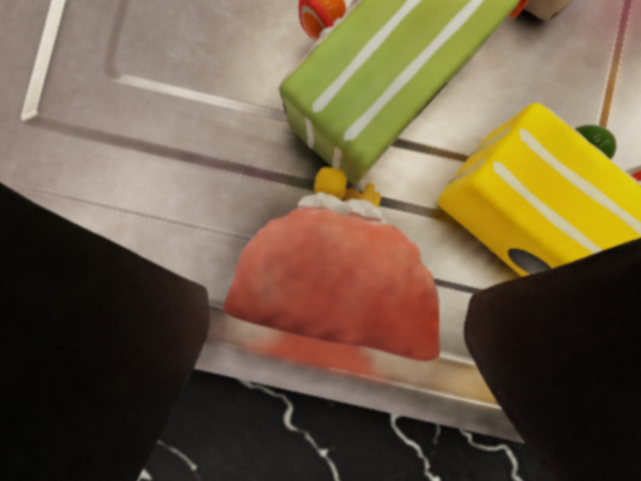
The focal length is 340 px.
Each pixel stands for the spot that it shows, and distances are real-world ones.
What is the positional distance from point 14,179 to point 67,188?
0.060ft

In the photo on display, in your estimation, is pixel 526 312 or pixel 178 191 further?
pixel 178 191

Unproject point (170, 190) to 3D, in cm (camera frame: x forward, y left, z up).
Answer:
(11.7, 5.1, 1.7)

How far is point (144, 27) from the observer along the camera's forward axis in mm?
120

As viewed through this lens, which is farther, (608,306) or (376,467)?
(376,467)

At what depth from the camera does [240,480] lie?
0.117 metres

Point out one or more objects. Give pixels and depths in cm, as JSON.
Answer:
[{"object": "salmon pink round cake", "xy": [372, 282], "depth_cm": 7.1}]

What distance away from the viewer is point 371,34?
0.092m

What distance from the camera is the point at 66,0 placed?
0.119m

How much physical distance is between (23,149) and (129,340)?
0.346 feet

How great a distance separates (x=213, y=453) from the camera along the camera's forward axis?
0.117m

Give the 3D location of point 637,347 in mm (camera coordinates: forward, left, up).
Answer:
(45, -42, -14)

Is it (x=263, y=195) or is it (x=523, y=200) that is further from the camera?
(x=263, y=195)

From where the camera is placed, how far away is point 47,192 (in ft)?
0.383

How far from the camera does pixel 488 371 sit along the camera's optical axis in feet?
0.261

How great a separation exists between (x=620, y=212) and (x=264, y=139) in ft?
0.353

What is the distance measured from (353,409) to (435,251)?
6.2 centimetres

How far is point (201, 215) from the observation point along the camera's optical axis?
0.117m
